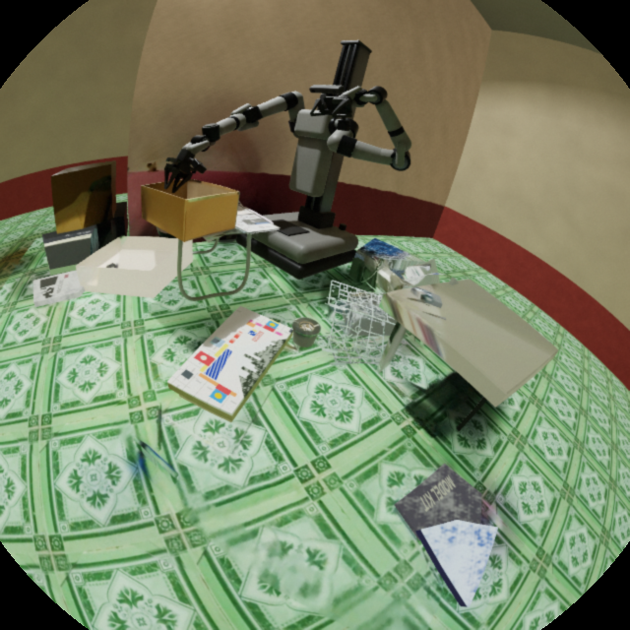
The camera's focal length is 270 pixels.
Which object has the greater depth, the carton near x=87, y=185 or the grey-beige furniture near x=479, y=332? My answer is the carton.
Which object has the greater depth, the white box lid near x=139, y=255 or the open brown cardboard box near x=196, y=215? My answer is the white box lid.
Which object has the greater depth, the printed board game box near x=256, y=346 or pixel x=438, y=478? My answer is the printed board game box near x=256, y=346.
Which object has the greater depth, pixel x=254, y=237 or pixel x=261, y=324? My answer is pixel x=254, y=237.
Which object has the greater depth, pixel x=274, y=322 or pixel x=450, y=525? My answer is pixel x=274, y=322.
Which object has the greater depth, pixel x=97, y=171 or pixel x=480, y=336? My answer is pixel x=97, y=171.
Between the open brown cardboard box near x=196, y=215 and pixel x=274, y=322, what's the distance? Just about 405 mm.
